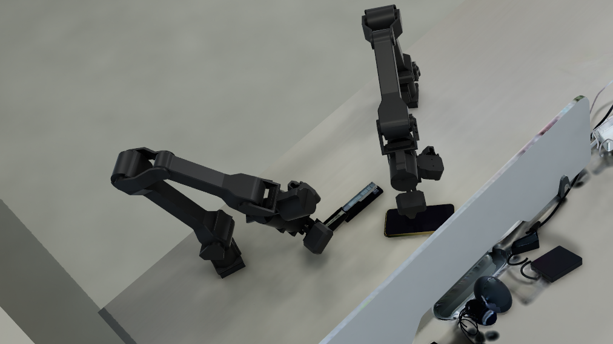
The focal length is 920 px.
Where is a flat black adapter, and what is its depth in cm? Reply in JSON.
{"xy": [560, 265], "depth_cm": 194.8}
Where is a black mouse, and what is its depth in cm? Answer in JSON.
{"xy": [491, 298], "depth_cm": 192.2}
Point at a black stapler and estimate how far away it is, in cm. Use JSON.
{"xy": [364, 202], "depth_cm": 216.8}
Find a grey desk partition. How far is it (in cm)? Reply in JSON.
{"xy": [561, 156], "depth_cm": 198.0}
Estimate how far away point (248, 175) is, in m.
1.903
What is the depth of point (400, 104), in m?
1.884
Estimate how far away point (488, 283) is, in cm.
193.8
